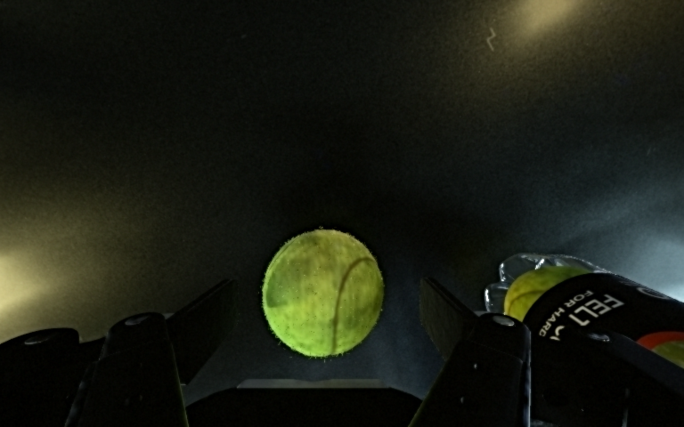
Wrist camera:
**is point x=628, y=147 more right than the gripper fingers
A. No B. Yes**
B

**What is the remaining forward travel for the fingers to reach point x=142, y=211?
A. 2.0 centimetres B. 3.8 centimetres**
B

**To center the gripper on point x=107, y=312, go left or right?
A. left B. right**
A

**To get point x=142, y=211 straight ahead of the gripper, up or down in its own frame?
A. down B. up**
B

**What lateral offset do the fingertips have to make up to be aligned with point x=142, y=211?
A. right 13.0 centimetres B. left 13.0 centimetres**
B

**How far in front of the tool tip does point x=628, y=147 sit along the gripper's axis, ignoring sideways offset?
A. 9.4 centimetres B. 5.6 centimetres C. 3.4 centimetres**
C

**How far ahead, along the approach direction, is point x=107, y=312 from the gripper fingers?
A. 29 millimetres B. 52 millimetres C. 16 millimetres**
B

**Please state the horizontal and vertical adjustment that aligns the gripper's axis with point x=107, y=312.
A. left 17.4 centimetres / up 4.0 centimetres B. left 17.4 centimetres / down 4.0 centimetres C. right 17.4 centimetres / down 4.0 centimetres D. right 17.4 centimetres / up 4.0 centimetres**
B

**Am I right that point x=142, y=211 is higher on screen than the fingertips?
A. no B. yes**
B

